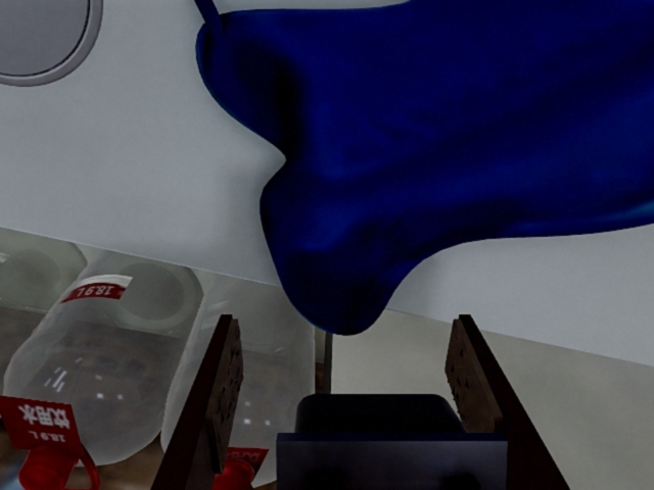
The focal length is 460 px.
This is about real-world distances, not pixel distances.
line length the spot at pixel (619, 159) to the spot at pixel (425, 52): 6.7 cm
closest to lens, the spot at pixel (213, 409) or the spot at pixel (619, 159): The spot at pixel (213, 409)
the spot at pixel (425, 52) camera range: 13.6 cm
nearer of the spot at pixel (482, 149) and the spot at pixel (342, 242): The spot at pixel (482, 149)
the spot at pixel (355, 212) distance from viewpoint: 15.5 cm
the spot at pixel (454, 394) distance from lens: 14.3 cm
